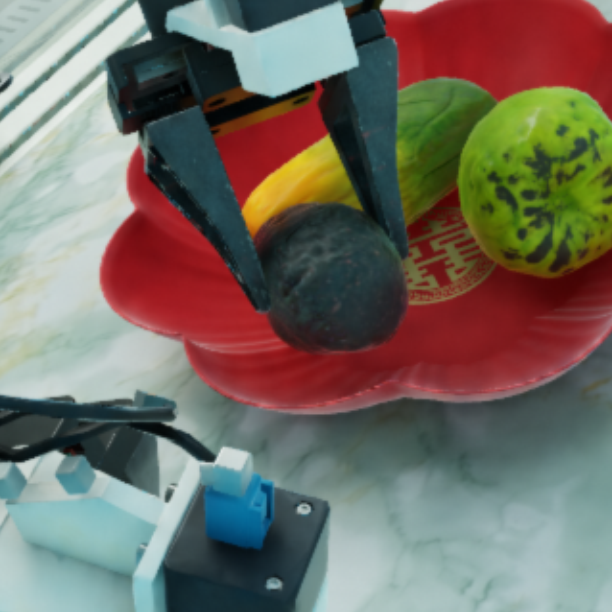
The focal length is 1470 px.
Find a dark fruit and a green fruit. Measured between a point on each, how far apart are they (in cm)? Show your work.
Dark fruit: pixel (346, 307), depth ~ 49.8 cm
Green fruit: pixel (536, 215), depth ~ 54.1 cm
Gap in the image plane ~ 8.4 cm
Depth gap = 54.1 - 49.8 = 4.3 cm
Straight-line distance = sqrt(gap in the image plane**2 + depth gap**2) = sqrt(8.4**2 + 4.3**2) = 9.4 cm
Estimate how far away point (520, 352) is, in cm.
54.8
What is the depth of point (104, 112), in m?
0.778
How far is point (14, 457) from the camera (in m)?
0.330
